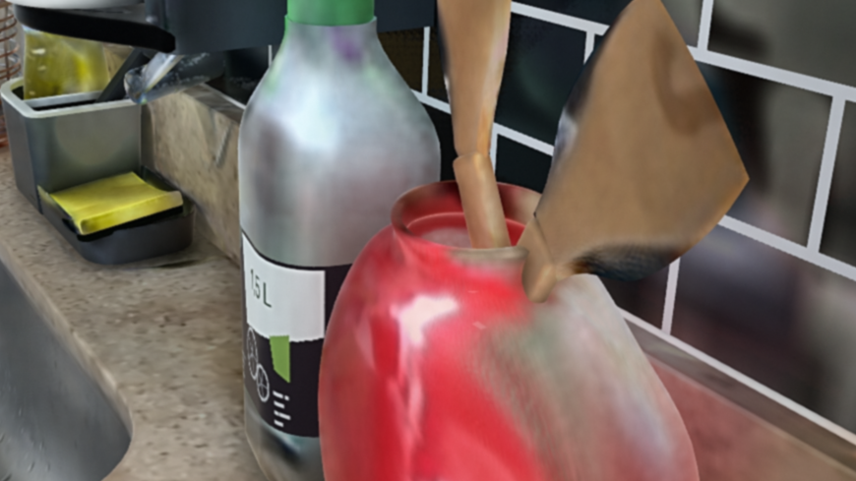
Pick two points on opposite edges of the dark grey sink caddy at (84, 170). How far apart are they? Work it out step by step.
Real size ~ 9.5 cm
Opposite edges: (29, 201), (140, 140)
Size in the image = sqrt((140 - 29)**2 + (201 - 140)**2) = 127 px
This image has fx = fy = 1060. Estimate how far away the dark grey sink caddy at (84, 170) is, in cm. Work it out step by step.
Distance from the camera = focal length * real size / size in the image = 1060 * 9.5 / 127 = 79.3 cm
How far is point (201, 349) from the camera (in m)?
0.604
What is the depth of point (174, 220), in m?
0.718
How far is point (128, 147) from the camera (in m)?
0.804
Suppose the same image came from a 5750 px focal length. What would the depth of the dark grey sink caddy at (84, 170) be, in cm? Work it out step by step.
Distance from the camera = focal length * real size / size in the image = 5750 * 9.5 / 127 = 430.1 cm
